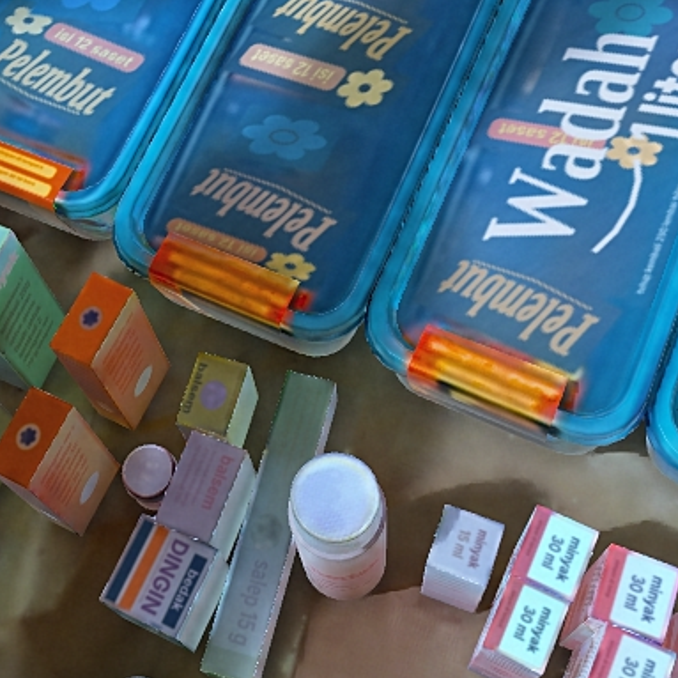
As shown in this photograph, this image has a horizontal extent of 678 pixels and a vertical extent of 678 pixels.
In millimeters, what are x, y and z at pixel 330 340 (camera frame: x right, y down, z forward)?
(-4, 0, 589)

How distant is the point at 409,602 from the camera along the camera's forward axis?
2.009 feet

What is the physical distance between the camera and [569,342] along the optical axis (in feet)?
1.901

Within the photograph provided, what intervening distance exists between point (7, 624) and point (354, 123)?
28.7 centimetres

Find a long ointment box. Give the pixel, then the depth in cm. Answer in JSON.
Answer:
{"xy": [292, 438], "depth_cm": 60.8}

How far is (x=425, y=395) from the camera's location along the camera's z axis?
630mm

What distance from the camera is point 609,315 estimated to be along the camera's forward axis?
0.582 m

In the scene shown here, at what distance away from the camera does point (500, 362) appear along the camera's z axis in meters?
0.568

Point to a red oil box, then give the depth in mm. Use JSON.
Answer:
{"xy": [609, 599], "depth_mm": 513}

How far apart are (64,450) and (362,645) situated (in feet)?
0.544

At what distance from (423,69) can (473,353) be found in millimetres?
153

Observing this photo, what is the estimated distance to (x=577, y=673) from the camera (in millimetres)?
545

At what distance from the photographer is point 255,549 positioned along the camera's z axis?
592mm

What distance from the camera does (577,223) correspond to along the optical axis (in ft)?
1.958

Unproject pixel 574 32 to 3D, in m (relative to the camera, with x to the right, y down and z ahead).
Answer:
(0.116, -0.150, 0.629)

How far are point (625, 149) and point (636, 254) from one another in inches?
2.08
